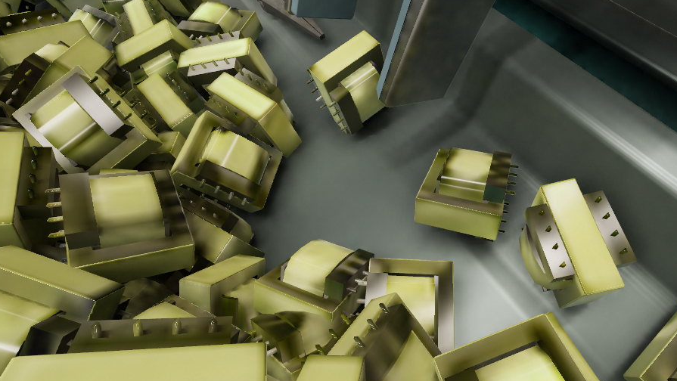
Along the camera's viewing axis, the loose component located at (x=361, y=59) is 10.4 centimetres out.
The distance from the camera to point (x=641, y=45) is 8.5 centimetres.
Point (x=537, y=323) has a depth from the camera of 5.4 centimetres.
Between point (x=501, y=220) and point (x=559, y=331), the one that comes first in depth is point (x=559, y=331).
